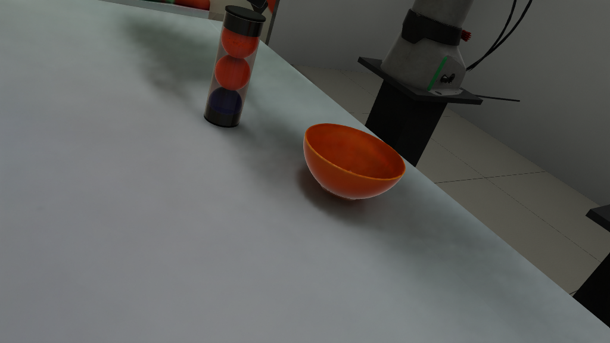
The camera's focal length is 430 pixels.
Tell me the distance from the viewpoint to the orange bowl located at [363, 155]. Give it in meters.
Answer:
~0.52m.
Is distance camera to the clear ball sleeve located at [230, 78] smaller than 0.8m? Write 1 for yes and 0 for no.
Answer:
1
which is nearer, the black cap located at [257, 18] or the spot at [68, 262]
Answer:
The spot at [68, 262].
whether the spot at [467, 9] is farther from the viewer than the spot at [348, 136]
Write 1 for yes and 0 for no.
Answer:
1
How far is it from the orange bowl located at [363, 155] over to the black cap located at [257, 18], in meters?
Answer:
~0.20m.
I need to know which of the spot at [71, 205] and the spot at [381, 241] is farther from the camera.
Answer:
The spot at [381, 241].
